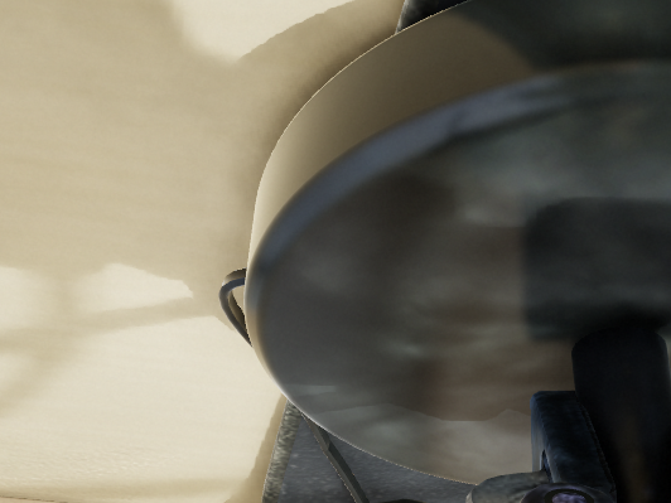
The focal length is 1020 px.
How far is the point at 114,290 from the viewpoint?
20.7 centimetres

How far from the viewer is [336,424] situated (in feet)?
0.62

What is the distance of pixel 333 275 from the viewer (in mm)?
150

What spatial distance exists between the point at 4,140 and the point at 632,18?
0.10 meters

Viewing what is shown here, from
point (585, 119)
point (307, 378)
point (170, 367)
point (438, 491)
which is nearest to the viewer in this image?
point (585, 119)

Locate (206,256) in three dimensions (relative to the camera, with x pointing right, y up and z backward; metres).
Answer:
(-0.024, -0.001, -0.195)

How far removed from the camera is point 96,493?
29.2 centimetres

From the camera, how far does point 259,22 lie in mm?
147

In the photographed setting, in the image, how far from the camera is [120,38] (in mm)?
152

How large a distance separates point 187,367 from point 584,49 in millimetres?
136

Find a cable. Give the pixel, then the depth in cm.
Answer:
[361,499], 26.0 cm

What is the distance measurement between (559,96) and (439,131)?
0.01 meters

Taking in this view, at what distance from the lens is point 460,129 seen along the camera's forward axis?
0.12 m

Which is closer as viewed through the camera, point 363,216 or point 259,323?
point 363,216

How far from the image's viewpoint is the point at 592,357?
15.7 centimetres

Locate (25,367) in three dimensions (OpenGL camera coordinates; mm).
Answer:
(-70, -26, -234)

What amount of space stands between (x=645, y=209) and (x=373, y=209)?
3.6 cm

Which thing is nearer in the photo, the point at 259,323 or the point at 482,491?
the point at 482,491
